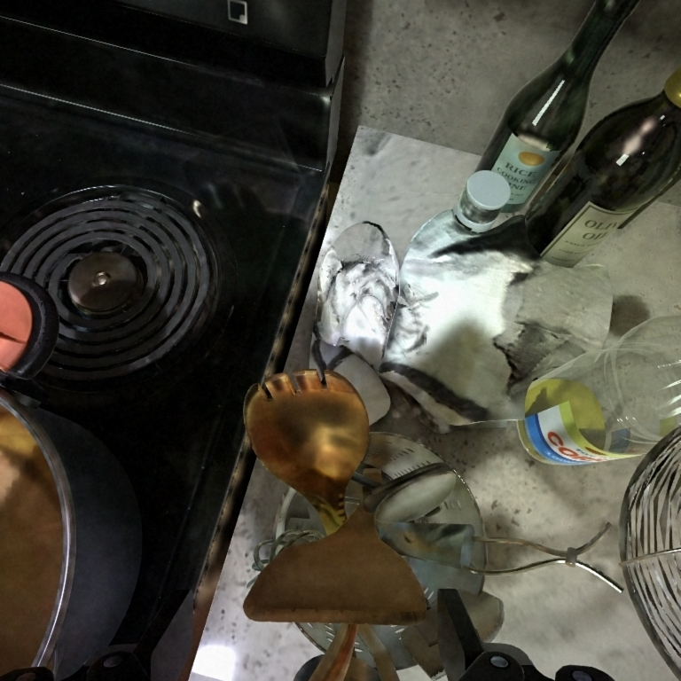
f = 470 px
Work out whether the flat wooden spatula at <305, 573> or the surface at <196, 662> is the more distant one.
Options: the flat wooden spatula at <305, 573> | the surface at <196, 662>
the surface at <196, 662>
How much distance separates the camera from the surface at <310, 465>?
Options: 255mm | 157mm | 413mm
255mm
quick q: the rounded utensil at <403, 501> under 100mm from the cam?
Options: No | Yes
No
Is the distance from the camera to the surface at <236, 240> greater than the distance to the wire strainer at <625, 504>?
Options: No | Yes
Yes
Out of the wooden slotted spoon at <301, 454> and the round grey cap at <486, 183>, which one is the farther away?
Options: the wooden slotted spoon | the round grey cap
the round grey cap
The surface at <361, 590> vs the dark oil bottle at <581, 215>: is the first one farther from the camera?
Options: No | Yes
No
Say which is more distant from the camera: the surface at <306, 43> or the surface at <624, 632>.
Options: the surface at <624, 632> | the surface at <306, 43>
the surface at <624, 632>
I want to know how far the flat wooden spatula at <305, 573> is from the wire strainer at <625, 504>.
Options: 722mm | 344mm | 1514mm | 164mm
164mm
